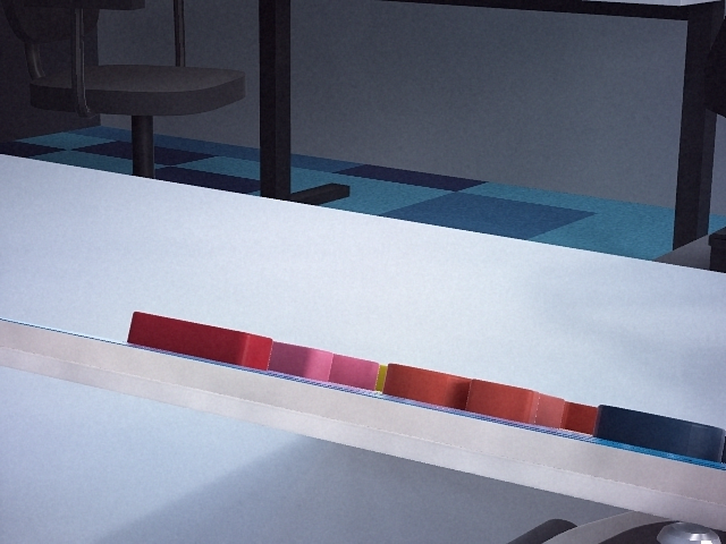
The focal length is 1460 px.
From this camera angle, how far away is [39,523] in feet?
1.216

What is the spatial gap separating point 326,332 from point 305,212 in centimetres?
20.2

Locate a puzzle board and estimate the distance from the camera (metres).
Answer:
[497, 445], 0.232 metres

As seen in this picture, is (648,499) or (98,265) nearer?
(648,499)

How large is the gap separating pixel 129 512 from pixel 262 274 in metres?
0.240

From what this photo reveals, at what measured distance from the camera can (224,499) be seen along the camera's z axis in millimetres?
386

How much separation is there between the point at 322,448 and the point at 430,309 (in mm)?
149

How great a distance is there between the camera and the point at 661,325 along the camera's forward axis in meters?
0.544

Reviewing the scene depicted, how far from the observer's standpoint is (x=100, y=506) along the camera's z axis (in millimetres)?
381

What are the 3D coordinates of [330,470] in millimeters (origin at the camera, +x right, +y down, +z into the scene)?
(-9, 55, 406)

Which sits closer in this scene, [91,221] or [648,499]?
[648,499]

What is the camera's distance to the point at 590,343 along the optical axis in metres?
0.522

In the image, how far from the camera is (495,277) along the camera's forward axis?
0.610 meters

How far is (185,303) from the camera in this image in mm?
567

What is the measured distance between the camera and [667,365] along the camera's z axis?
49.9cm

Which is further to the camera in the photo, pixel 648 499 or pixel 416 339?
pixel 416 339

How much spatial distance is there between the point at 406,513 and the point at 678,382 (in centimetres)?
14.2

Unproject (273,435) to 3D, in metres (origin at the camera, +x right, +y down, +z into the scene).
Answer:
(-0.026, 0.049, 0.431)
